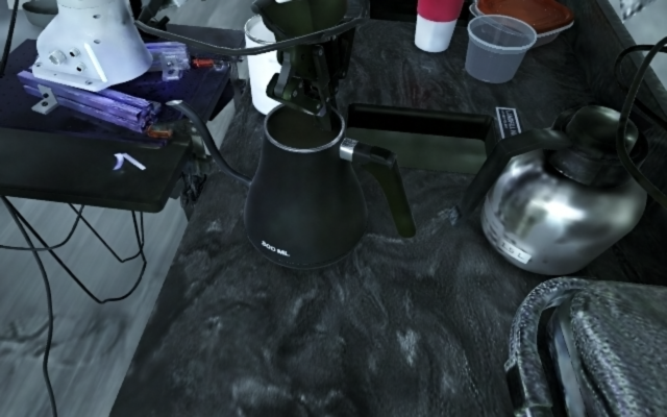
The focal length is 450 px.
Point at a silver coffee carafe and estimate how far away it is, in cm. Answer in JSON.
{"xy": [566, 196], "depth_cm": 45.2}
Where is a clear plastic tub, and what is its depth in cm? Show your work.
Pixel: (488, 63)
Endpoints: (498, 83), (504, 15)
Apparent span = sqrt((504 - 498)^2 + (83 - 15)^2) = 68 px
Physical span ≈ 12.7 cm
Depth = focal length * physical span / apparent span = 450 * 12.7 / 68 = 84.0 cm
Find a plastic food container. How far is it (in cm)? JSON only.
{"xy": [543, 40], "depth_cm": 86.7}
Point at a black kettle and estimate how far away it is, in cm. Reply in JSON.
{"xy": [299, 184], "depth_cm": 44.1}
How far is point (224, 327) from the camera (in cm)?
47.8
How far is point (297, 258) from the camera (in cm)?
49.1
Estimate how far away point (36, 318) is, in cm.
139.5
